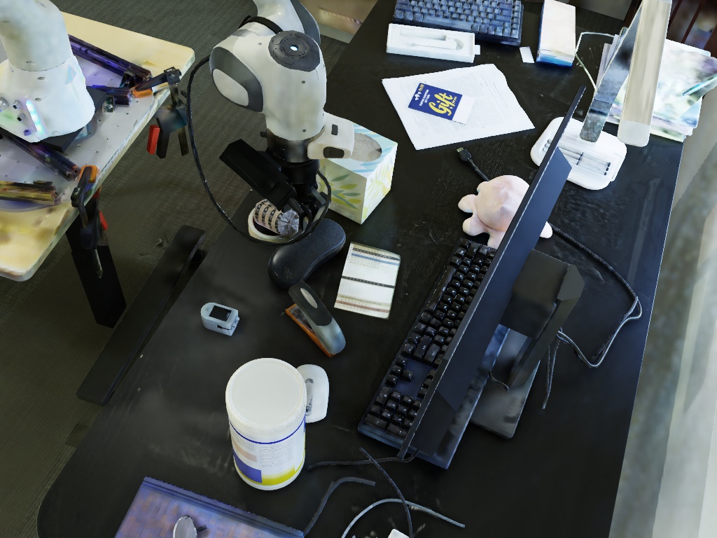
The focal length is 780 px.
Order the white paper sheets near (489,119) and the black computer monitor near (538,312) by distance to the camera: which is closest?
the black computer monitor
Does the desk lamp near (640,59) lie farther from the camera than the gift card near (430,94)? (yes/no)
no
The surface at (157,504) — depth?
3.6 ft
depth from camera for the wipes canister near (288,457)
3.6 ft
distance camera the surface at (178,356)
4.2 ft
